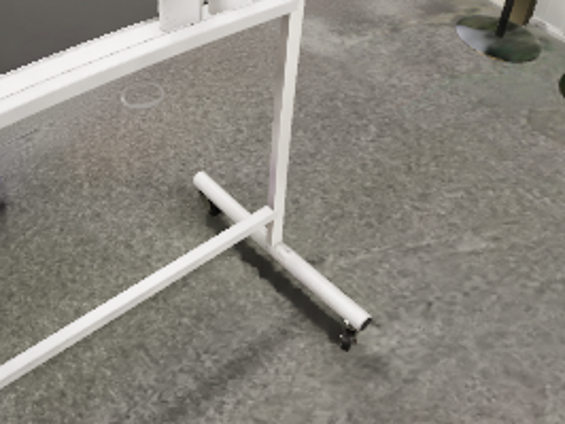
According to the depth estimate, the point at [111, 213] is 1.49m from the camera.
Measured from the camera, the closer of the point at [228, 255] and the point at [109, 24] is the point at [228, 255].
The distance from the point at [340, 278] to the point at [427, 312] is 0.21m.
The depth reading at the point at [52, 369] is 1.19m.
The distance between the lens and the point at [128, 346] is 1.25m.
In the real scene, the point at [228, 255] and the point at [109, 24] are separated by 1.13m, point to point.
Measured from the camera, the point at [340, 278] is 1.40m away.
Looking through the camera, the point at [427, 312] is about 1.34m away.
